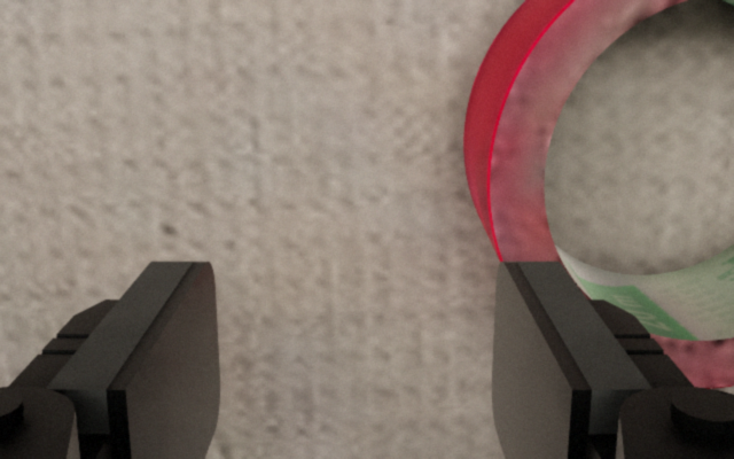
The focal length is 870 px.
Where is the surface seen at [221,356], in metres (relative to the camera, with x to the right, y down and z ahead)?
(-0.041, 0.036, 0.243)

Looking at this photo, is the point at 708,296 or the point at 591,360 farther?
the point at 708,296

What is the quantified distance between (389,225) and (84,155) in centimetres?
8.3

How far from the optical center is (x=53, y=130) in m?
0.226

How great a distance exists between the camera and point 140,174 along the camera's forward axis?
229 millimetres

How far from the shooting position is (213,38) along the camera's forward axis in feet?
0.721

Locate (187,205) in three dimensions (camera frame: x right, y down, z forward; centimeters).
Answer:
(-4.8, -0.6, 23.2)

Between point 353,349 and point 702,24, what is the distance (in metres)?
0.125

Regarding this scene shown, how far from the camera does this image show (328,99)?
22.4 cm

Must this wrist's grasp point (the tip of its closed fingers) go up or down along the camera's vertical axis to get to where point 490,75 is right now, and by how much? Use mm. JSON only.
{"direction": "up", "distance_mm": 51}

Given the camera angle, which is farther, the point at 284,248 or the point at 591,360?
the point at 284,248

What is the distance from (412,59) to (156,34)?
0.214 ft

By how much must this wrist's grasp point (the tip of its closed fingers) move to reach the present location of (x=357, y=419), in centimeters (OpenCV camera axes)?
(-0.1, 4.0, 14.6)

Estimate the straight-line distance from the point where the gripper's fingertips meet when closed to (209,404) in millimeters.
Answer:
19

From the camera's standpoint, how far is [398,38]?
22.0cm

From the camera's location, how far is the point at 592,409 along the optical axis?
0.232 ft

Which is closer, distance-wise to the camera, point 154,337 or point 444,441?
point 154,337

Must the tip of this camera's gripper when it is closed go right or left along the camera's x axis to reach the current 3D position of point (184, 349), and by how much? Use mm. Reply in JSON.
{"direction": "left", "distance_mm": 18}

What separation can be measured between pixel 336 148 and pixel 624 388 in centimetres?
16.3

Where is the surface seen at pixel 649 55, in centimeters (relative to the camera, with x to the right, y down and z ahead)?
(7.2, -4.4, 22.1)

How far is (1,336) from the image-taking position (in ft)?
0.793

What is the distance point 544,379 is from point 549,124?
0.353 ft

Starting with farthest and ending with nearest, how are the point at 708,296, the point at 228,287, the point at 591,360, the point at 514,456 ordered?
the point at 228,287 → the point at 708,296 → the point at 514,456 → the point at 591,360

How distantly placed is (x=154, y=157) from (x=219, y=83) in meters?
0.027

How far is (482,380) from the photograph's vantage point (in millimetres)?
246

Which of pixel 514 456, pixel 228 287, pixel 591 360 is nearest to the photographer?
pixel 591 360

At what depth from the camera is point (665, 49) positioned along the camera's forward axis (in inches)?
8.69
